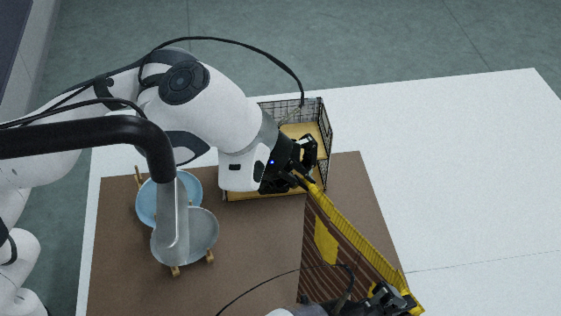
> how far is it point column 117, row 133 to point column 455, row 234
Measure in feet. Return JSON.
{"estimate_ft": 4.3}
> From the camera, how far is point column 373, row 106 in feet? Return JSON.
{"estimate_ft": 6.3}
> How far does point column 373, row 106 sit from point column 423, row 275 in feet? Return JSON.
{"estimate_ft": 2.3}
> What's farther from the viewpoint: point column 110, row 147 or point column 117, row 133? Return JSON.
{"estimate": "point column 110, row 147"}
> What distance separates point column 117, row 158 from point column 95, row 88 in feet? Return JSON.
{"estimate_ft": 3.1}
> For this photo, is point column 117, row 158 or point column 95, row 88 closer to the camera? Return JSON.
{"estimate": "point column 95, row 88"}
